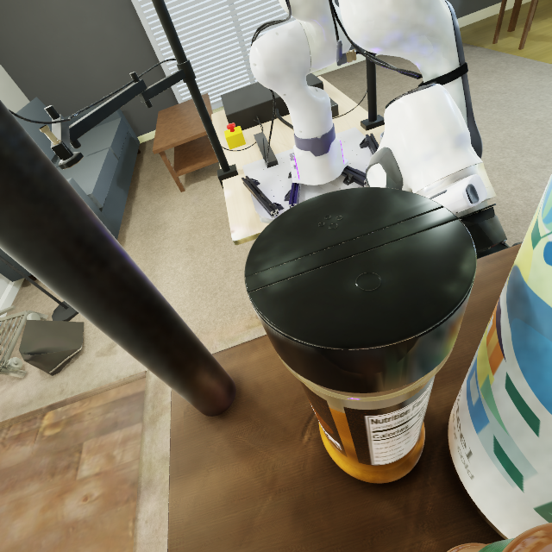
How long would a straight line from pixel 404,423 to the dark bag at 72,348 be? Answer in cm. Return JSON.
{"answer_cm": 204.5}
Tell me the distance from the camera to the dark bag at 72,348. Answer in cm. Return JSON.
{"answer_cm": 171.8}
what is distance of pixel 439,219 to the camera
Answer in cm. Return JSON.
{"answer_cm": 7.3}
What is the depth value of pixel 504,394? Answer in cm. Return JSON.
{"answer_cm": 8.0}
Looking at this photo, what's the depth of pixel 133,545? Answer in cm. Return JSON.
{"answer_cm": 109.3}
